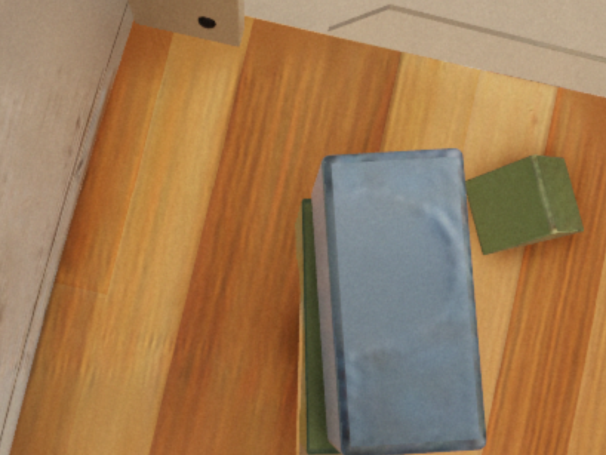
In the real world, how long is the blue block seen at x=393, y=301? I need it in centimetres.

6 centimetres

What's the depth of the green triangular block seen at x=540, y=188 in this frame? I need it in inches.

10 inches

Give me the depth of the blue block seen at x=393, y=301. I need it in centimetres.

14 centimetres

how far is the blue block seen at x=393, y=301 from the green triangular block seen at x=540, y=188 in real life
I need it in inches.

6 inches

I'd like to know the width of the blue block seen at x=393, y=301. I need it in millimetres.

33 millimetres

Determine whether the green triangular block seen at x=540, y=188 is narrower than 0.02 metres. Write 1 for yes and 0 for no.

0

